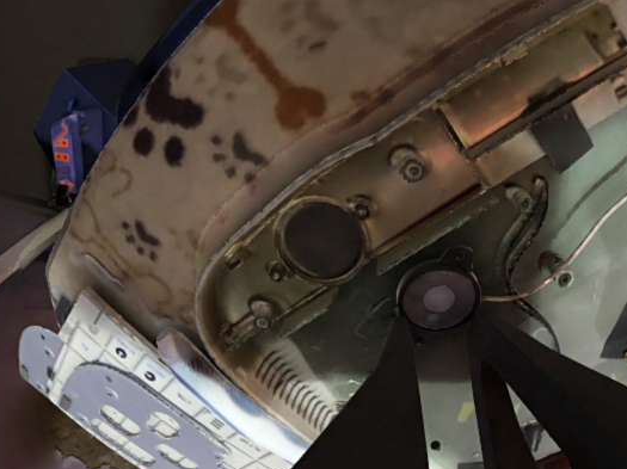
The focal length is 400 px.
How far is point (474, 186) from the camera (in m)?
0.09
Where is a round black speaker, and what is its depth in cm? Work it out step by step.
Location: (420, 295)
Edges: (399, 313), (475, 277)
Apparent span = sqrt((475 - 399)^2 + (313 - 277)^2) = 84 px
Real span: about 2.2 cm
Depth = focal length * real span / apparent span = 400 * 2.2 / 84 = 10.5 cm
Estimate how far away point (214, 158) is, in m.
0.10
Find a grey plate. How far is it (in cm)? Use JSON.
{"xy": [117, 388], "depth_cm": 13.8}
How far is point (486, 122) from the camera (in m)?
0.07
